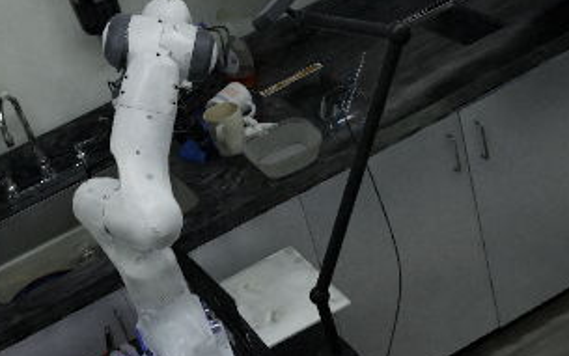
From this vantage point, how far off is the cabinet door at [562, 233] in meters? Leave out the unit.
2.92
From this vantage point, how far off is the cream mug at [219, 116] in meters? Leave out the unit.
2.62
Compare point [163, 73] with the translucent plastic food tub at [290, 148]: which one is closer to the camera?
point [163, 73]
Could you tell me how far apart the cabinet door at [562, 233] and the translucent plastic food tub at [290, 148] really are in meters? Leave out the unit.
0.86
What's the range from the camera to point [318, 245] in meters? Leave out the unit.
2.55
How far is point [235, 217] from where the picture was taken in meters? Leave out the unit.
2.40
